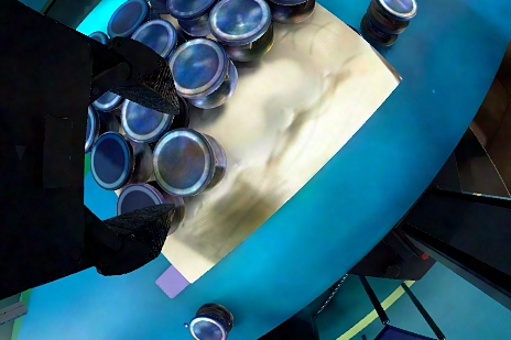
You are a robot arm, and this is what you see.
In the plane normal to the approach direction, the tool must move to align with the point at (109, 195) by 212 millimetres left and 61 millimetres down.
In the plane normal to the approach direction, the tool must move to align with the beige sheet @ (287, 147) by 92 millimetres right and 12 millimetres up.
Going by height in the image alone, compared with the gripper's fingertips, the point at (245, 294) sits lower.
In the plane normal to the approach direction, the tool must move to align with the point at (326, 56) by 135 millimetres right and 107 millimetres up.
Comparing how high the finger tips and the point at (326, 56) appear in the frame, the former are lower.
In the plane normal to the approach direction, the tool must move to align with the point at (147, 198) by 35 millimetres left and 37 millimetres down.
